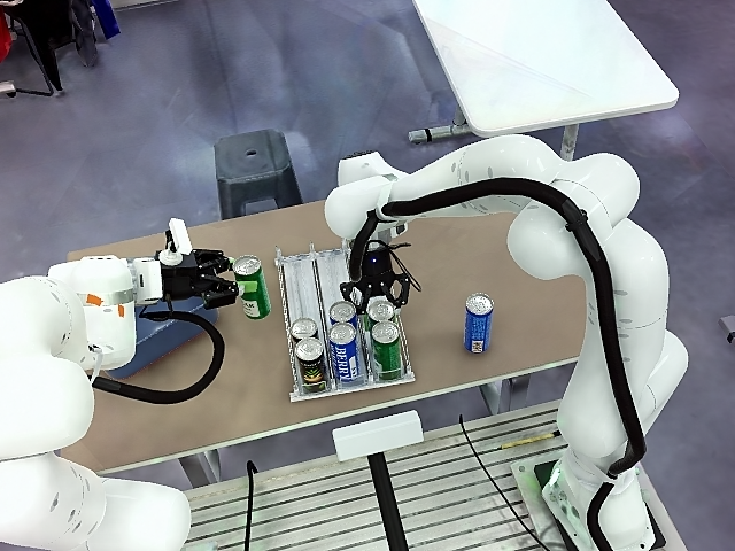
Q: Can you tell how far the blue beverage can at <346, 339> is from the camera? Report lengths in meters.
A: ~1.40 m.
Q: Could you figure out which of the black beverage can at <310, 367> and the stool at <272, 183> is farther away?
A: The stool.
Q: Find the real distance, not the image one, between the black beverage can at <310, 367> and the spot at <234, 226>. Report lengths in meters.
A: ~0.54 m.
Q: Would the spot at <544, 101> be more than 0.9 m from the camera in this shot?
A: Yep.
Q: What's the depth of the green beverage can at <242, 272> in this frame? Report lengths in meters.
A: ~1.39 m.
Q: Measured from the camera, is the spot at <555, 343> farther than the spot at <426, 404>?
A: Nope.
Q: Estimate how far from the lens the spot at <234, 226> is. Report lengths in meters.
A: ~1.82 m.
